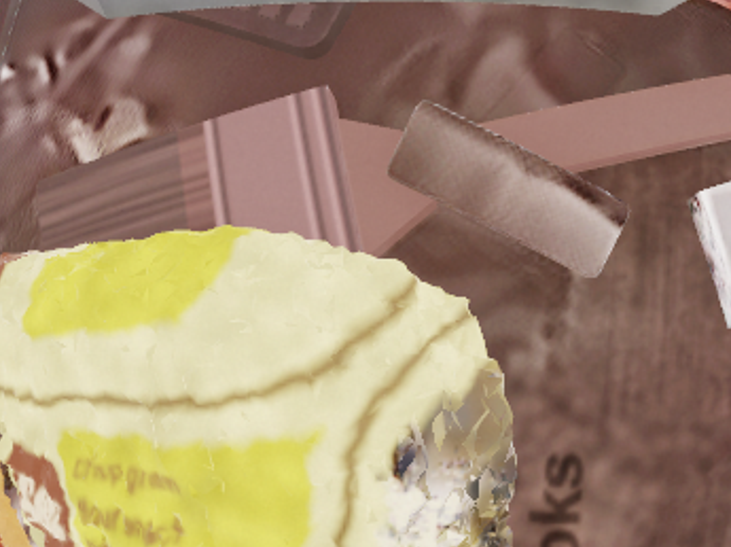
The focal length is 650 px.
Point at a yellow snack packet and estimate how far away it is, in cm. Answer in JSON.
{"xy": [229, 406], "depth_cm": 14.5}
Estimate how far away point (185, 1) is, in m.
0.017
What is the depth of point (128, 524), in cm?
15.2
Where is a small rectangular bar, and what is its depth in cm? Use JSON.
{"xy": [479, 185], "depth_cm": 18.6}
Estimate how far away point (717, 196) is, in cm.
18.6
